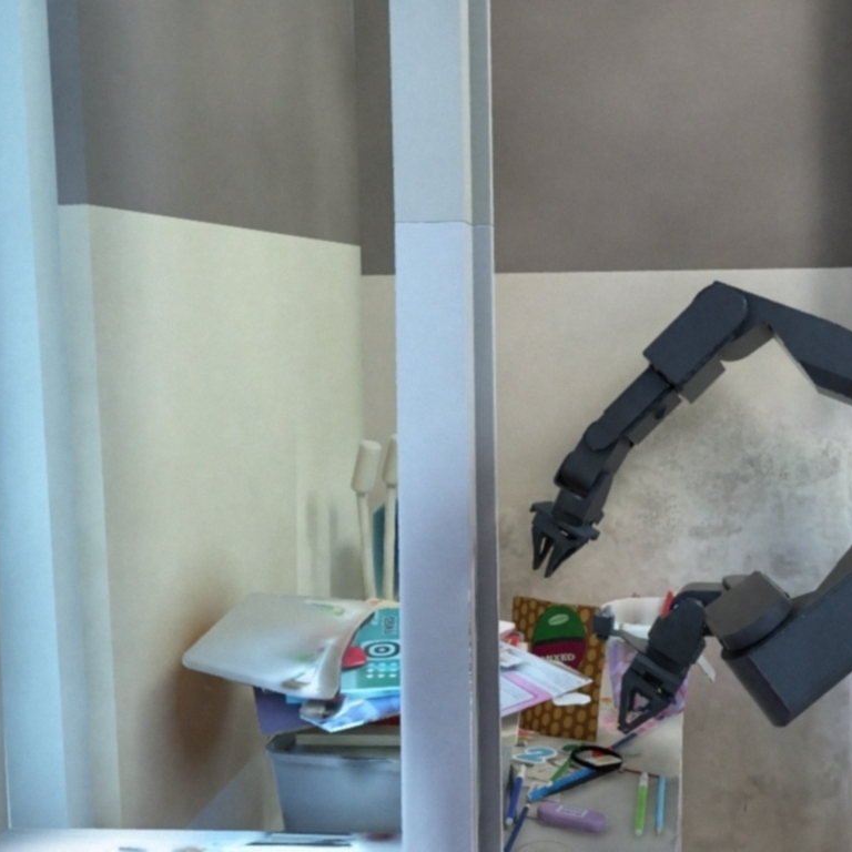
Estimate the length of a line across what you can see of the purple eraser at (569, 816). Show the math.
Real size ≈ 8.3 cm
Edges: (537, 809), (606, 825)
Size in the image = √((606 − 537)² + (825 − 809)²) = 71 px
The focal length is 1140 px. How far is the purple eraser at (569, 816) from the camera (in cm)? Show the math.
Distance from the camera = focal length × real size / size in the image = 1140 × 8.3 / 71 = 133.3 cm
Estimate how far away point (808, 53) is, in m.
1.806
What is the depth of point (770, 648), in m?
1.112
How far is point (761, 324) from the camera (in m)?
1.692
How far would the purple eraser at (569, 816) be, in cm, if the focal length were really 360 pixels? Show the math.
Distance from the camera = focal length × real size / size in the image = 360 × 8.3 / 71 = 42.1 cm
